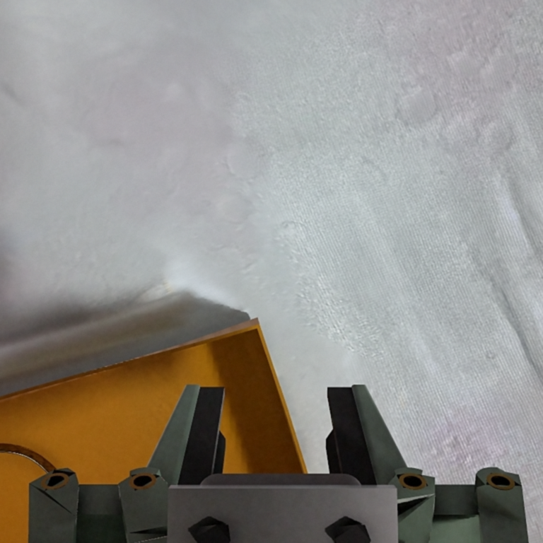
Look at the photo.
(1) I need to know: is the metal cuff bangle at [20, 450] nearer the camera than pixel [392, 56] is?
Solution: yes
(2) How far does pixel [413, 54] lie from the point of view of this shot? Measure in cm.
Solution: 36.4 cm
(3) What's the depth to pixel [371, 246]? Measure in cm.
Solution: 35.4 cm
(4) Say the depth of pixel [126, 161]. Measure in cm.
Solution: 35.5 cm
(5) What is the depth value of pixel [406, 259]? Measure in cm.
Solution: 35.1 cm
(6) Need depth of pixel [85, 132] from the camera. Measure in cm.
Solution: 35.7 cm
